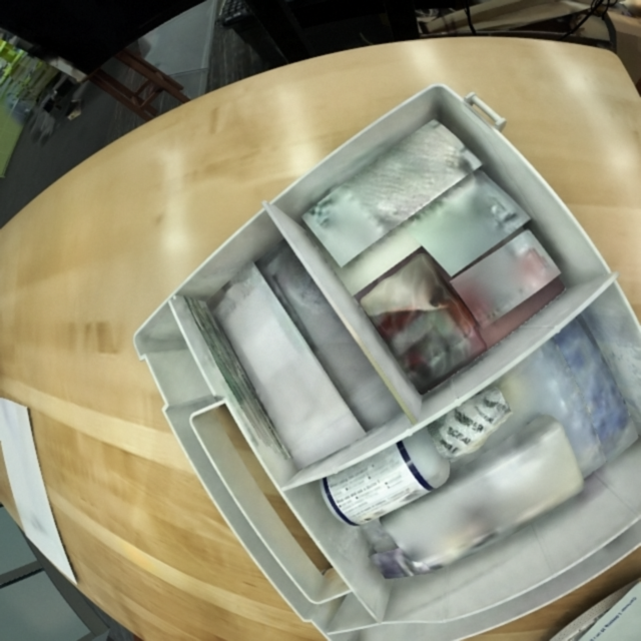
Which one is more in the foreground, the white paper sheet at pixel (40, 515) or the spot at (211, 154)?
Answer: the spot at (211, 154)
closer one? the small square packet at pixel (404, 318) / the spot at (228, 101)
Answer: the small square packet at pixel (404, 318)
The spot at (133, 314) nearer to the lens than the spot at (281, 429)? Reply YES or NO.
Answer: NO
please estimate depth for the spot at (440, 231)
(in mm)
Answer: roughly 134mm
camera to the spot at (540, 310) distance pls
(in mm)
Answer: roughly 129mm
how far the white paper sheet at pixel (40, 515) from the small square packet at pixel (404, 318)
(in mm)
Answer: roughly 570mm
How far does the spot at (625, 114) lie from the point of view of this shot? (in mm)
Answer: roughly 108mm
